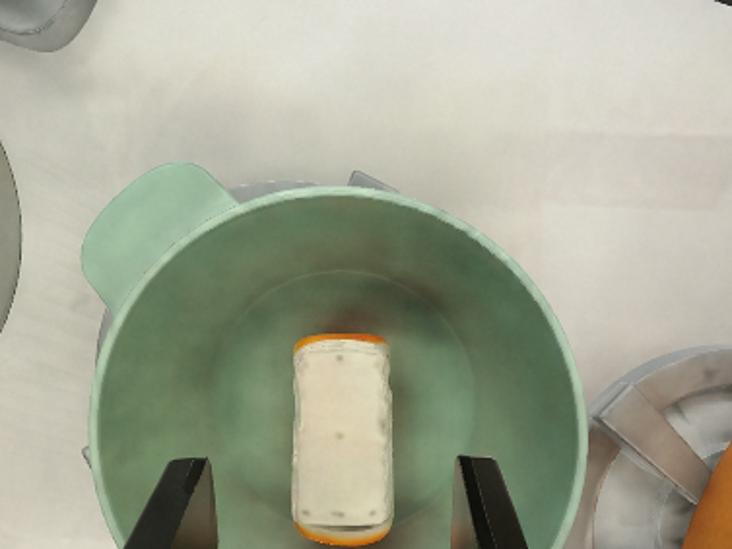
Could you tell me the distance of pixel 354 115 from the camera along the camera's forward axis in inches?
8.97

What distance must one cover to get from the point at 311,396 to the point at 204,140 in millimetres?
113

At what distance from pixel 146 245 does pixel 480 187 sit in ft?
0.417

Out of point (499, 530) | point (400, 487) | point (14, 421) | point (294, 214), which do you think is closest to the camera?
point (499, 530)

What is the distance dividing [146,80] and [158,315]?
0.106 meters

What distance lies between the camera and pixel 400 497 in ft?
0.619

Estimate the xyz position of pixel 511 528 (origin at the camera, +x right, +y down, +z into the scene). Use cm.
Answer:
(2.0, 3.5, 8.3)

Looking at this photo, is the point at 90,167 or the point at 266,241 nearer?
the point at 266,241

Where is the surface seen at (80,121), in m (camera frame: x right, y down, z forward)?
(-0.103, -0.055, 0.225)

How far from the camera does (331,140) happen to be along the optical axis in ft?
0.745

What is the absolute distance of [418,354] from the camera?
18.9cm

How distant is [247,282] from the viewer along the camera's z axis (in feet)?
0.604

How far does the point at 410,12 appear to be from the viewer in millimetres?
229

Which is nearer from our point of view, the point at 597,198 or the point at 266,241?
the point at 266,241

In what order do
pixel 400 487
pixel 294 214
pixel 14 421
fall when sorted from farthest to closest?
pixel 14 421, pixel 400 487, pixel 294 214

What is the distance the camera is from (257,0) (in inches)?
8.98

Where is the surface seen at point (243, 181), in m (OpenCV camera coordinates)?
(-0.044, -0.034, 0.226)

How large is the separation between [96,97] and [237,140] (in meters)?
0.053

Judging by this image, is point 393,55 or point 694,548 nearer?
point 694,548

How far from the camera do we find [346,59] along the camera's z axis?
0.228m

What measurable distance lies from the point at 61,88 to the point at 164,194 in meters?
0.112

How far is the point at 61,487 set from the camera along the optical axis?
0.724 feet

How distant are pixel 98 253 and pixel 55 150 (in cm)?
10.0
